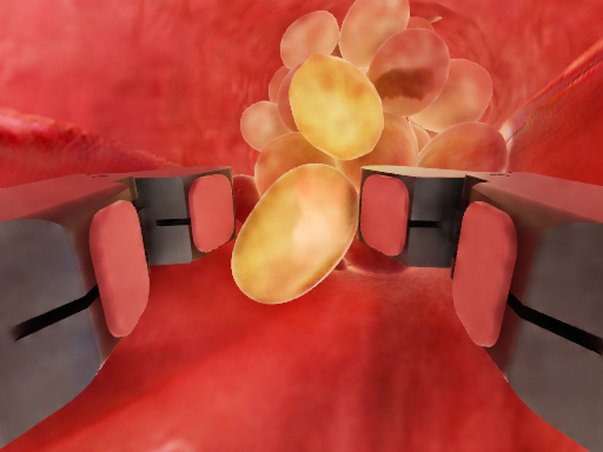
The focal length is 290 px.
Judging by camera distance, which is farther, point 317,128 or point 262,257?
point 317,128

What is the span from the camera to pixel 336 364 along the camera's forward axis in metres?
0.156

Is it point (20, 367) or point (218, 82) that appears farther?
point (218, 82)

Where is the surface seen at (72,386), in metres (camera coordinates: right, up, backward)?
(-0.050, -0.035, -0.064)

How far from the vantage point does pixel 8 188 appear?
8.3 centimetres

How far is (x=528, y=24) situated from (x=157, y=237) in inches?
8.79

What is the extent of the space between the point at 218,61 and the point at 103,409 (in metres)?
0.213

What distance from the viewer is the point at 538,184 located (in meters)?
0.085

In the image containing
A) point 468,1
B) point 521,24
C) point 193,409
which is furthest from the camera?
point 468,1

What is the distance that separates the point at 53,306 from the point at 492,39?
26.7 cm

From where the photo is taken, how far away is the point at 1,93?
125mm

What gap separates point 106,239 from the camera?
0.227 ft

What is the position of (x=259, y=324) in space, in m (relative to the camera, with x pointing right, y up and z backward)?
(-0.023, -0.054, -0.162)

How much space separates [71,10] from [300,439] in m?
0.213

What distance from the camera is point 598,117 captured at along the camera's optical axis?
118 mm

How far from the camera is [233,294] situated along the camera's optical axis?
172 mm

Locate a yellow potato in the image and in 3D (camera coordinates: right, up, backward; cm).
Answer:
(331, 125), at (1.7, 5.5, -16.2)

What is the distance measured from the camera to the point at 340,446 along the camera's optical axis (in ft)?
0.408
